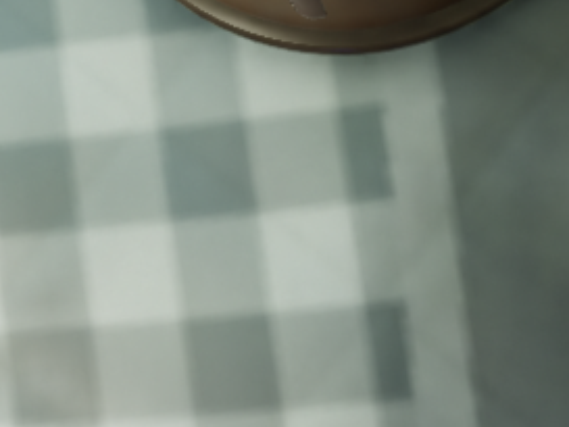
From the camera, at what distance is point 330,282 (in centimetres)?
18.1

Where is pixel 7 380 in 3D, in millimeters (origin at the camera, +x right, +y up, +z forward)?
(-30, -18, 185)

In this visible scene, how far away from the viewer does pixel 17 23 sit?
7.50 inches

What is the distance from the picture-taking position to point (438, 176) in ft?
0.592

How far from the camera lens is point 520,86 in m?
0.181

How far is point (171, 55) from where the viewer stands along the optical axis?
7.37 inches

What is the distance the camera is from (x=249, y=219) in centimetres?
18.3

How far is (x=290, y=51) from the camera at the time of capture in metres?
0.184

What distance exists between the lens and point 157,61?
187 millimetres

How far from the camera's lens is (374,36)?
0.180 meters
